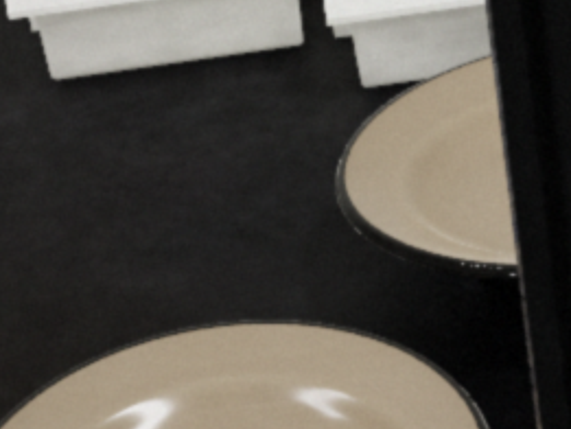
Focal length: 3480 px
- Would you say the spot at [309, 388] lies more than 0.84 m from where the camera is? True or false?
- True.
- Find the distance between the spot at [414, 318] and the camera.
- 1.62 m.
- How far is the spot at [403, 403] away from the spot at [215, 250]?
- 0.22 m.
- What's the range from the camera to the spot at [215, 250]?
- 1.69 m.
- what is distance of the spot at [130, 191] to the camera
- 1.74 m.
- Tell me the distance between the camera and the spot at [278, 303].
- 1.65 m.
